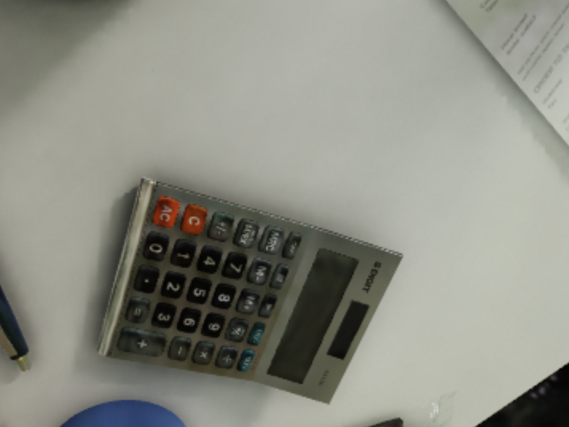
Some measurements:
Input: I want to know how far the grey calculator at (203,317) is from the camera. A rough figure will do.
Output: 19 cm
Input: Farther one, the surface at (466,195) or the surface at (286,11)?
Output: The surface at (466,195)
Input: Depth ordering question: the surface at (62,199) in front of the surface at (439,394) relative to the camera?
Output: Yes
